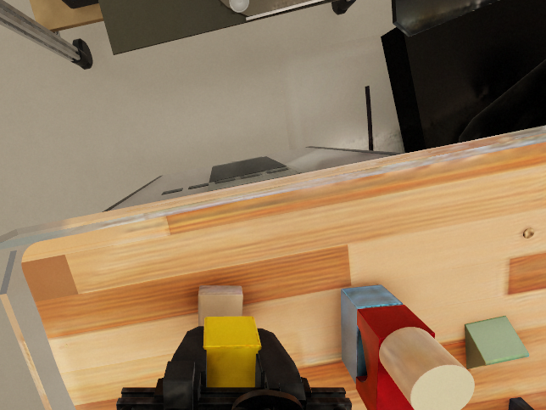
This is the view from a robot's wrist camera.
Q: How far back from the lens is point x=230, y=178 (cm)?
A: 34.2
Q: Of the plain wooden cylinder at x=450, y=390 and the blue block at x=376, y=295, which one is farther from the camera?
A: blue block
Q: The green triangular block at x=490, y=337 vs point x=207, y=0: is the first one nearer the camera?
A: No.
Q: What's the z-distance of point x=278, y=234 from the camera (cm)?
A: 21.9
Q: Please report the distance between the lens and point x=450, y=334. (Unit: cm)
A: 25.7
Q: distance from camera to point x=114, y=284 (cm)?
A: 20.5
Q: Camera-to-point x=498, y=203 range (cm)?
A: 24.1
